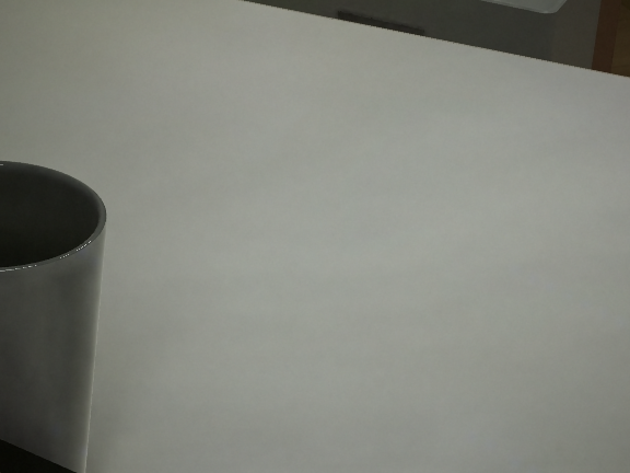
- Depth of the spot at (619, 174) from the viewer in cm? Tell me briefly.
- That's 101.2 centimeters.
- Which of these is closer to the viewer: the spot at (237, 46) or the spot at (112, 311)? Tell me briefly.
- The spot at (112, 311) is closest.
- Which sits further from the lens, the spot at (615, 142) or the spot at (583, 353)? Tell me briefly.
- The farther one is the spot at (615, 142).
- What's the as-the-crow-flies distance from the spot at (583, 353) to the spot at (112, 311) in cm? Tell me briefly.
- My estimate is 21.9 centimeters.
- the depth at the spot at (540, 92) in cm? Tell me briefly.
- I'd estimate 110.4 centimeters.
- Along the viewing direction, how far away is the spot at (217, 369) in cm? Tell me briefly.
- Roughly 81.0 centimeters from the viewpoint.
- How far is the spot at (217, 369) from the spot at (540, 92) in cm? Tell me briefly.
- It's about 37.5 centimeters.
